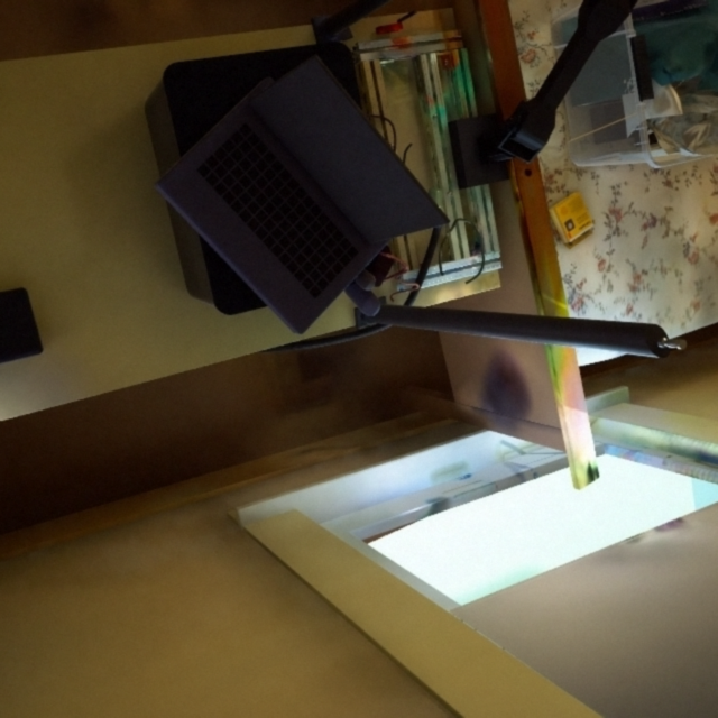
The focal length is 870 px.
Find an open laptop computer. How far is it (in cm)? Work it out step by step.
Pixel: (264, 205)
Edges: (228, 112), (358, 274)
Span in pixels = √((358 − 228)² + (274 − 112)²) = 208 px
Physical span ≈ 35.5 cm
Distance from the camera = focal length × physical span ÷ span in pixels = 870 × 35.5 ÷ 208 = 148.5 cm
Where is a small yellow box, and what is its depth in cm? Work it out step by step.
Pixel: (569, 223)
Edges: (556, 227), (588, 213)
Span in pixels = √((588 − 556)² + (227 − 213)²) = 35 px
Physical span ≈ 8.5 cm
Distance from the camera = focal length × physical span ÷ span in pixels = 870 × 8.5 ÷ 35 = 211.3 cm
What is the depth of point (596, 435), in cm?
238.4
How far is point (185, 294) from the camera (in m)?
1.66
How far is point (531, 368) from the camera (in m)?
2.02
